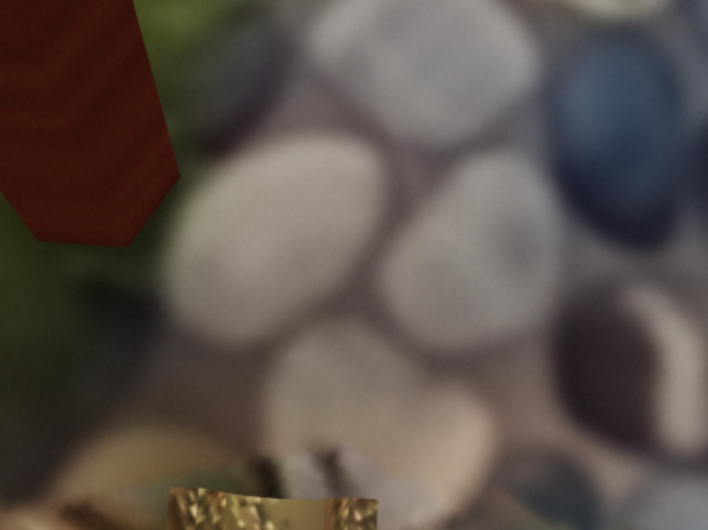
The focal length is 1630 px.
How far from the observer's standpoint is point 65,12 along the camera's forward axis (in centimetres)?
24.1

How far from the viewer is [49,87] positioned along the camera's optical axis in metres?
0.25

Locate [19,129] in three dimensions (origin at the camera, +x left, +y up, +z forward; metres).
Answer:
(0.054, 0.022, 0.264)

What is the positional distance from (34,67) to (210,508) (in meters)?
0.09

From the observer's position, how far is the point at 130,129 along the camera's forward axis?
0.28m

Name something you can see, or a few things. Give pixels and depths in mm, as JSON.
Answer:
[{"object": "red stand", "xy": [15, 36], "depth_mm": 234}]

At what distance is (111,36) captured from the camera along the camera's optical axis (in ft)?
0.84

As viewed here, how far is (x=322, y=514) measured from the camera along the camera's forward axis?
0.29 m

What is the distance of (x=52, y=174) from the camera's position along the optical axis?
0.922 ft

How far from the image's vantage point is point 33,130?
0.867ft

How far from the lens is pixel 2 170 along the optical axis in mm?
281

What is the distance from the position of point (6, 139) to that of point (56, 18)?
36mm

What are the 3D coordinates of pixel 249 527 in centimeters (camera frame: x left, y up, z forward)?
(1.8, -4.6, 29.0)
